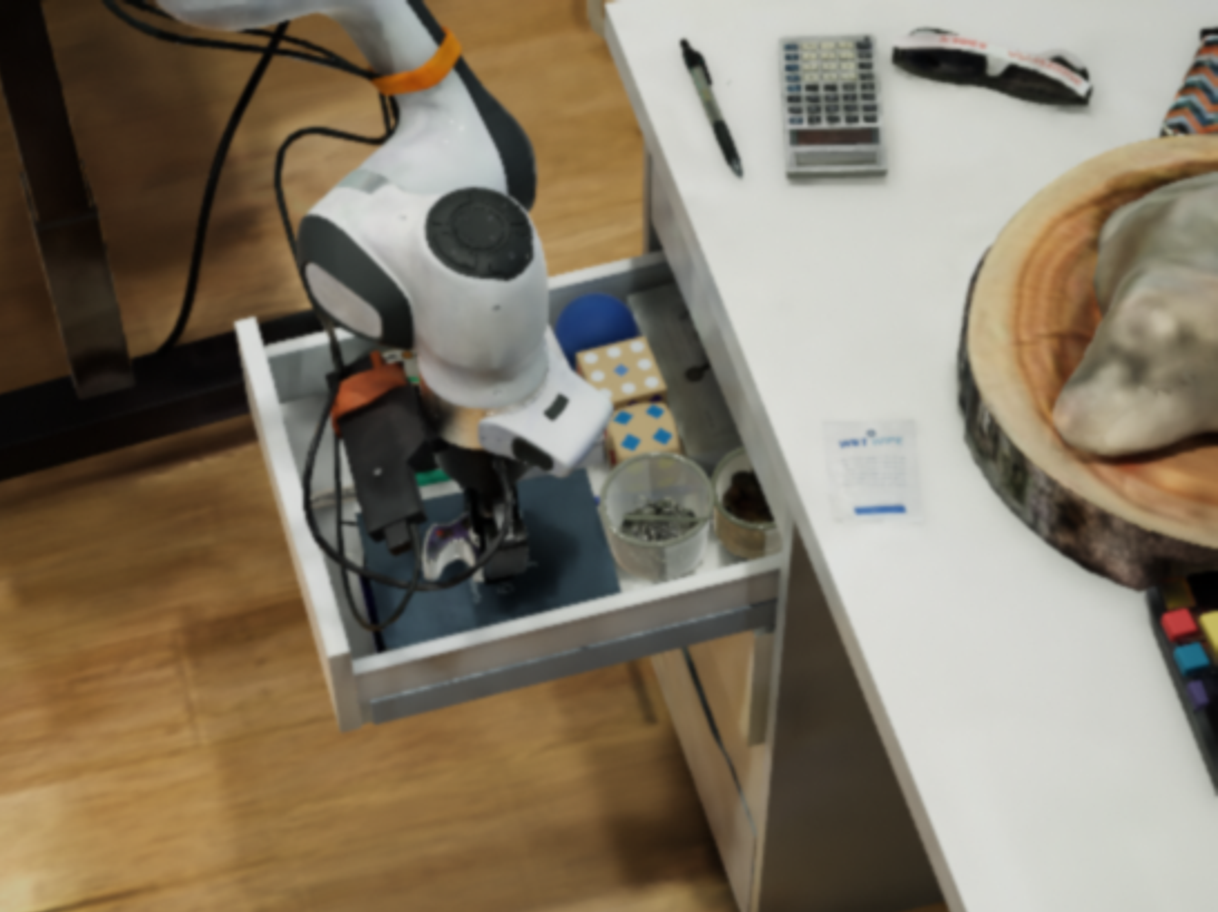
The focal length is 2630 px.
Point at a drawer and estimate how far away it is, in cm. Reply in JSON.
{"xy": [685, 690], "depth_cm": 235.9}
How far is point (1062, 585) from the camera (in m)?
1.636
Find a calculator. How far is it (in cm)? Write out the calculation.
Location: (846, 88)
Endpoints: (781, 110), (883, 103)
Apparent size = sqrt((883 - 781)**2 + (110 - 103)**2) = 102 px
Real size ~ 7.2 cm
Distance = focal length * real size / apparent size = 2630 * 7.2 / 102 = 185.6 cm
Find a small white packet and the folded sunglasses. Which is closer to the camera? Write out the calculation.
Small white packet: pixel (859, 480), depth ~ 168.9 cm
Folded sunglasses: pixel (913, 50), depth ~ 189.2 cm
Depths: 168.9 < 189.2
Closer to the camera: small white packet
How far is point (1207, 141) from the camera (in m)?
1.738
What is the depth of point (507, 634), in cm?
187.8
